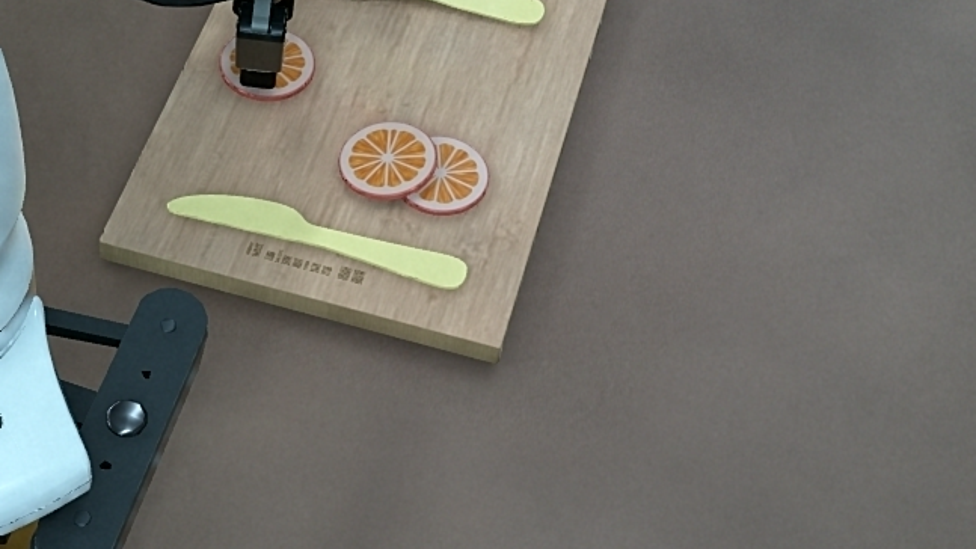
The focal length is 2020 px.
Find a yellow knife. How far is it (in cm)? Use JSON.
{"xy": [430, 267], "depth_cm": 115.6}
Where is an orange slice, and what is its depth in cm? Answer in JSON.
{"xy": [460, 174], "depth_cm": 120.2}
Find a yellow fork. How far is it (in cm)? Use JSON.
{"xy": [503, 3], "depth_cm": 129.9}
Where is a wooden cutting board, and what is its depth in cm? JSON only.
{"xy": [403, 70], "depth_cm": 125.6}
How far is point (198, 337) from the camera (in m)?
0.750
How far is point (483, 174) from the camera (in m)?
1.204
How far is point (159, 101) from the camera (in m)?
1.236
